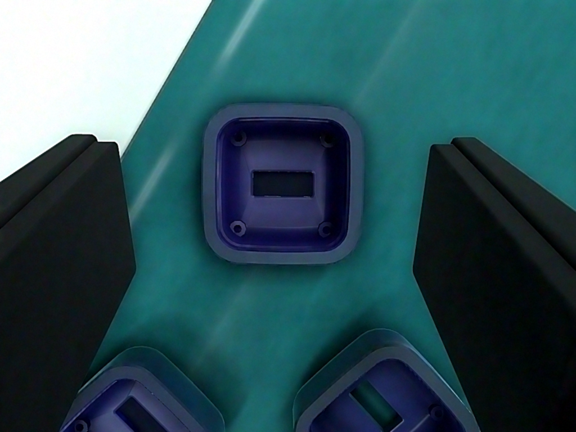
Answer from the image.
Give the depth of the dark square housing at (302, 210) relative to the camera. Report lengths in mm. Return JSON. Answer: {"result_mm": 108}
If you measured straight from point (336, 63) to the dark square housing at (302, 210) with a ruler, what would you get (mm)? Return JSON. Answer: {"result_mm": 33}
Depth-wise, point (110, 295) or point (125, 367): which comes first? Return JSON. Answer: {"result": "point (110, 295)"}
What is the depth value of point (274, 341) (mm)? Return JSON. Answer: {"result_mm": 114}
how far between point (274, 341) and point (125, 367)
Report lengths in mm. Return JSON. Answer: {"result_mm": 34}
What distance is point (147, 334) from the camera at (mm)? Return JSON. Answer: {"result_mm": 112}
What's the range from the camera to point (108, 347) (mm)? Return JSON. Answer: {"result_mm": 111}
How far away does point (336, 63) sit from the point where this was shot (mm)? Return JSON. Answer: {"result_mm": 109}
